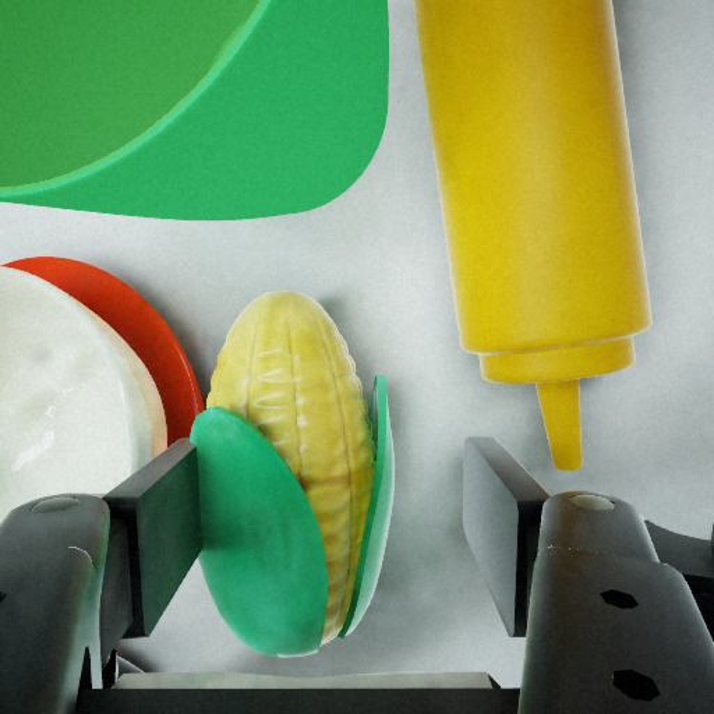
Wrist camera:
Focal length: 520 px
What three-part shift, in the hand's frame, reaches the spot at pixel [222, 629] in millimetres? Just the number. Use signs: + is right and up and forward.
-35, -57, +31
Operator check: the spot at pixel [583, 393] left or right of TCP?
right
wrist cam: the spot at pixel [583, 393] above or below the jaws' center line, how far
Measure in millimetres. Just the number. Count up as positive.
+18
Which ways, and how much each, should the gripper shift so its fingertips land on the spot at pixel [190, 371] in millimetres? Just the number. Count right and up and forward as positive.
-39, +21, +21
find the forward offset of the spot at pixel [583, 393] from the fingertips along the tool axis
Measure in millimetres. Just the number.
7
